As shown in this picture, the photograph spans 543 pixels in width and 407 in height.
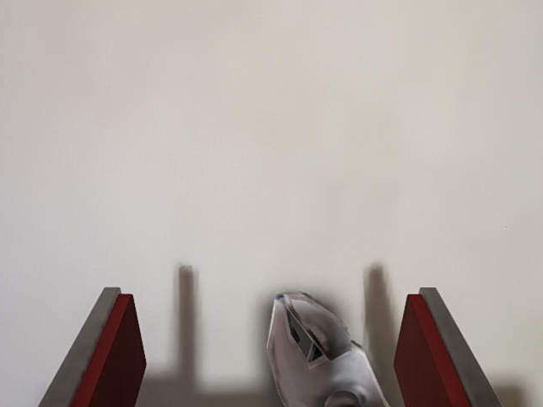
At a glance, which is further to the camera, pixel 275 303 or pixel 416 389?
pixel 275 303

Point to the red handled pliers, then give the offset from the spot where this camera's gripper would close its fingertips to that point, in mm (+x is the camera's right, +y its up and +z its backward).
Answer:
[305, 381], offset (13, -37, -62)

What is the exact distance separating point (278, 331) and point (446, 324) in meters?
0.08

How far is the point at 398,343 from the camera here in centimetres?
10.6

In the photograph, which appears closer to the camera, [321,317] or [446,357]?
[446,357]

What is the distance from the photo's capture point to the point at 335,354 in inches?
6.47

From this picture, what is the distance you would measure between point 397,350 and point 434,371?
2.4 cm

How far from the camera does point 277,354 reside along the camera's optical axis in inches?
6.50

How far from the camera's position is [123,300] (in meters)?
0.10

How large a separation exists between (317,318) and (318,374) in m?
0.02

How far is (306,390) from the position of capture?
16.7cm

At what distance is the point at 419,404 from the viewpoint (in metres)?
0.09

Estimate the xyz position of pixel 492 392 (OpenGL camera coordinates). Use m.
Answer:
(0.037, -0.032, -0.076)

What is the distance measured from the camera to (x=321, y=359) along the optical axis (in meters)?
0.17

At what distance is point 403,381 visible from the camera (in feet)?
0.34

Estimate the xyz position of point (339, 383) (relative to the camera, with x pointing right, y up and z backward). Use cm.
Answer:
(2.5, -6.7, -16.8)

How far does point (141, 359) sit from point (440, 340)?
0.218 feet

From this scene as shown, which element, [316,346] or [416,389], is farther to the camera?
[316,346]
